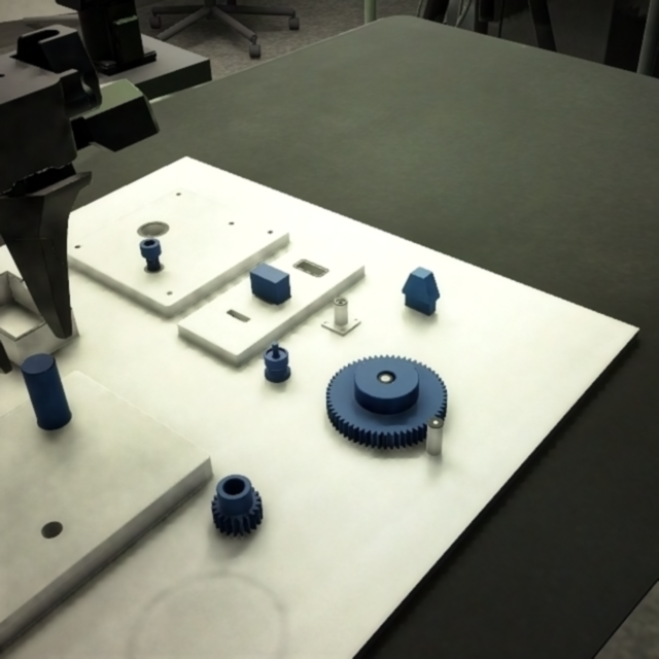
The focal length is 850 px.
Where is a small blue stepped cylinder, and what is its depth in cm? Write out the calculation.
Location: (274, 371)
Edges: (276, 341), (278, 382)
Apparent size = √((278 - 276)² + (382 - 341)²) = 41 px
True size ≈ 2.3 cm
Depth = focal length × true size / apparent size = 850 × 2.3 / 41 = 47.7 cm
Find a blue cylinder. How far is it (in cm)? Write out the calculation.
Location: (38, 378)
Edges: (35, 355), (58, 428)
Apparent size = √((58 - 35)² + (428 - 355)²) = 77 px
True size ≈ 3.9 cm
Depth = focal length × true size / apparent size = 850 × 3.9 / 77 = 43.1 cm
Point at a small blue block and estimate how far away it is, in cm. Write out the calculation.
Location: (424, 287)
Edges: (405, 283), (439, 297)
Apparent size = √((439 - 405)² + (297 - 283)²) = 37 px
True size ≈ 2.2 cm
Depth = focal length × true size / apparent size = 850 × 2.2 / 37 = 50.5 cm
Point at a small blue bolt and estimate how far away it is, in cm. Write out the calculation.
Location: (153, 253)
Edges: (148, 237), (155, 271)
Apparent size = √((155 - 148)² + (271 - 237)²) = 35 px
True size ≈ 2.2 cm
Depth = focal length × true size / apparent size = 850 × 2.2 / 35 = 53.4 cm
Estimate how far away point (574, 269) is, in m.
0.56
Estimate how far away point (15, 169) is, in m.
0.31
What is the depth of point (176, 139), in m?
0.73
